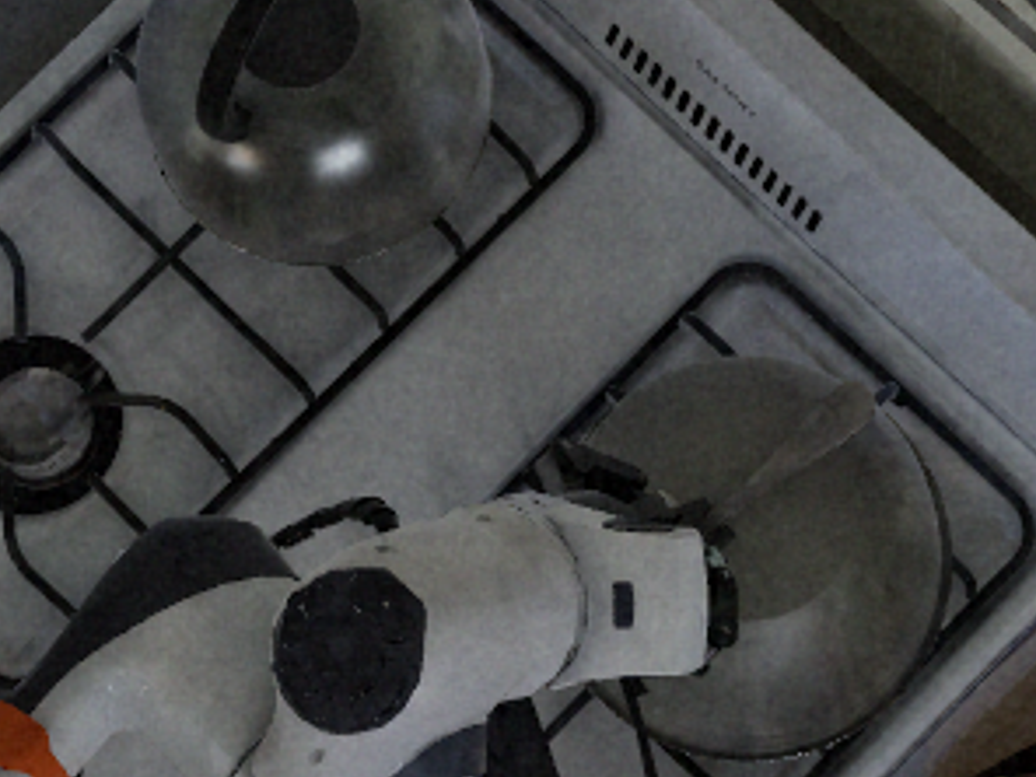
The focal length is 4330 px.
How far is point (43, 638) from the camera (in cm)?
234.8
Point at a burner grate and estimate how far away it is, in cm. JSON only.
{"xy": [33, 134], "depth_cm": 238.6}
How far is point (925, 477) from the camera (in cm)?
227.2
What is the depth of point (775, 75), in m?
2.282
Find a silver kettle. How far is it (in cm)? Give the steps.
Position in the image: (327, 1)
Edges: (140, 111), (478, 23)
Size in the image = √((478 − 140)² + (111 − 23)²) = 349 px
True size ≈ 18.5 cm
Depth = focal length × true size / size in the image = 4330 × 18.5 / 349 = 229.5 cm
